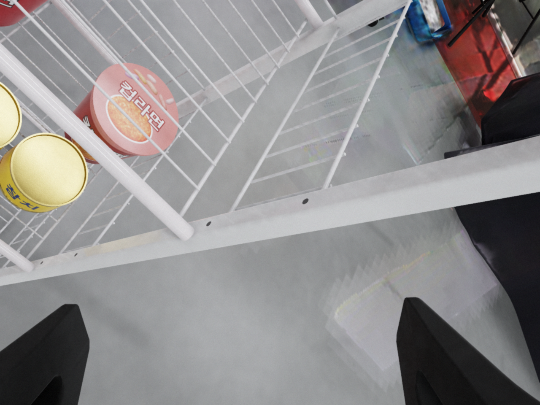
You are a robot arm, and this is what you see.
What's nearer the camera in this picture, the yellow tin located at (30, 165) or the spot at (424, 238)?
yellow tin located at (30, 165)

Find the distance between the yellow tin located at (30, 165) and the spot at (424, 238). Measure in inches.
58.9

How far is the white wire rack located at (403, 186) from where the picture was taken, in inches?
7.9

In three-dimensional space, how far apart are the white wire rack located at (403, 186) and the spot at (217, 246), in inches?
5.3

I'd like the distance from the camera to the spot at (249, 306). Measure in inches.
43.6

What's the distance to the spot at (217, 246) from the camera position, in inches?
11.7

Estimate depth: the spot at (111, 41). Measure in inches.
38.2

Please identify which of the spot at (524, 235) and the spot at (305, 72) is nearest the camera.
spot at (305, 72)

